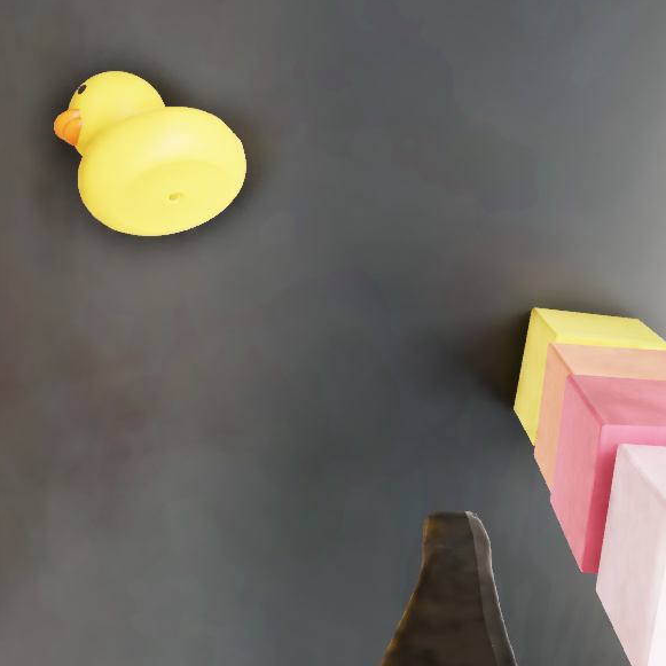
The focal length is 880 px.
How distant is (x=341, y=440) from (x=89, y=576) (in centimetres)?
10.2

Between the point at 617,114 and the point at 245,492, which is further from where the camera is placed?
the point at 245,492

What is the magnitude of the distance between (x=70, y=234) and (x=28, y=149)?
0.095 feet

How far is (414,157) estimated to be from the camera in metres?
0.269

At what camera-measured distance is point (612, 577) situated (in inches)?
7.08

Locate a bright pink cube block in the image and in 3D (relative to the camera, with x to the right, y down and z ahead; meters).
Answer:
(582, 514), at (0.054, 0.039, 0.191)

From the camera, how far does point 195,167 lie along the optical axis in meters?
0.242

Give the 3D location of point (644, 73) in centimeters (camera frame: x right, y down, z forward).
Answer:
(9.2, -7.7, 26.1)

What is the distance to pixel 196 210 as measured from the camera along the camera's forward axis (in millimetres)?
260

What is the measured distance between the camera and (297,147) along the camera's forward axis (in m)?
0.269

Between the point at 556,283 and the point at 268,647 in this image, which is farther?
the point at 268,647

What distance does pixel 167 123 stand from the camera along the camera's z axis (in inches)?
9.17

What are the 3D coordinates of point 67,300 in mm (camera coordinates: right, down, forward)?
(-86, -10, 284)

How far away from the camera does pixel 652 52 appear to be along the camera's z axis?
0.850 ft

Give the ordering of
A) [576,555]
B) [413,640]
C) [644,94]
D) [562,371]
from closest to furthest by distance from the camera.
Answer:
[413,640], [576,555], [562,371], [644,94]

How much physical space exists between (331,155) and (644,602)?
16.1 cm

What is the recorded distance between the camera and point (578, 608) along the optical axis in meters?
0.306

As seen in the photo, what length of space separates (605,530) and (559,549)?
12.0cm

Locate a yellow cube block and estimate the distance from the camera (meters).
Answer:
(543,323), 0.262 meters

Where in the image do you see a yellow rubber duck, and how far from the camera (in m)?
(200,157), 0.238 m
